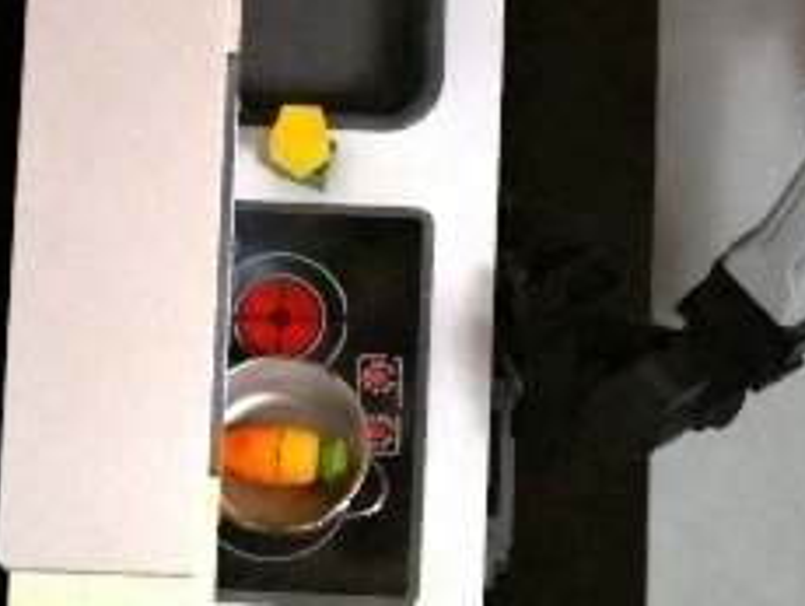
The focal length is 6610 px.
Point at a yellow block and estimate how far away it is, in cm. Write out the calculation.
Location: (299, 145)
Endpoints: (299, 105), (299, 177)
Apparent span = 177 - 105 = 72 px
Physical span: about 4.8 cm
Distance from the camera = focal length * physical span / apparent span = 6610 * 4.8 / 72 = 440.7 cm
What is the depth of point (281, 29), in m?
4.54
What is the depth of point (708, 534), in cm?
446.3
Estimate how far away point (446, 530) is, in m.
4.35
